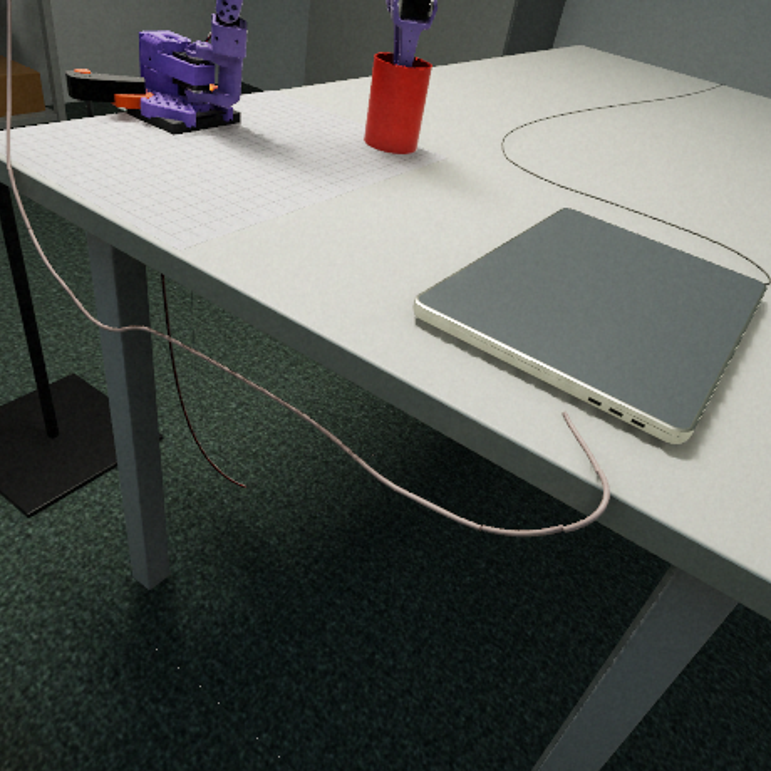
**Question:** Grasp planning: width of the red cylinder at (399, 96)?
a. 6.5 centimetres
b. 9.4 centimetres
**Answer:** a.

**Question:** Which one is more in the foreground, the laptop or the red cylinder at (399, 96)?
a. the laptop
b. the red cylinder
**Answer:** a.

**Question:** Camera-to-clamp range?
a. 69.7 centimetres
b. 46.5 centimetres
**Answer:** a.

